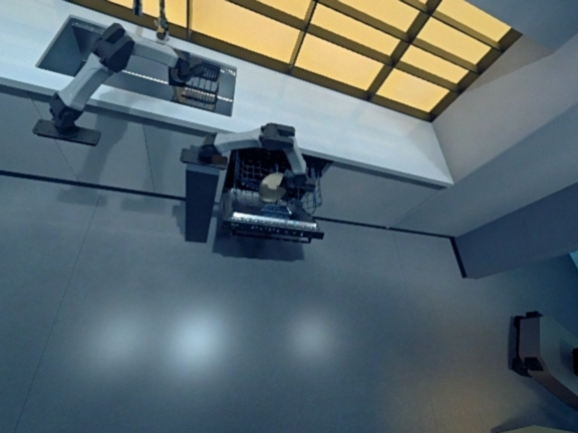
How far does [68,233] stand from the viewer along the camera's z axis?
66.52 inches

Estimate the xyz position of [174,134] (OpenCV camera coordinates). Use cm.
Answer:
(-57.9, -41.8, 140.3)

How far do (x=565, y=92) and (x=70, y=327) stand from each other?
2.81 m

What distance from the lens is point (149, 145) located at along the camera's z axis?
147.4 centimetres

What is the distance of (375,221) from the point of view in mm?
2325

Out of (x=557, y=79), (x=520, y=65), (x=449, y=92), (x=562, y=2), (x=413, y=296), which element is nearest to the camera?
(x=562, y=2)

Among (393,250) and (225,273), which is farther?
(393,250)

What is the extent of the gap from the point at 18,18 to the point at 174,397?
1.96 metres

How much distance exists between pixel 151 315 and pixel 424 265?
2.30 meters

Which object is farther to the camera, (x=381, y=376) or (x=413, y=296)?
(x=413, y=296)

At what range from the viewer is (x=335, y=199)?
199.6cm

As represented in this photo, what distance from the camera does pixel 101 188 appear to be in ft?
6.11

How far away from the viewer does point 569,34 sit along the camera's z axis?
123.5 centimetres

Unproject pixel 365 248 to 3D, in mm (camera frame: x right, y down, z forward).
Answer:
(702, 285, 2354)

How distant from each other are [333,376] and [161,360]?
1082 mm

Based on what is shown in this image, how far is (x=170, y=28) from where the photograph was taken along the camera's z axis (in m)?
1.54

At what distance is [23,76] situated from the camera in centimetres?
113.6
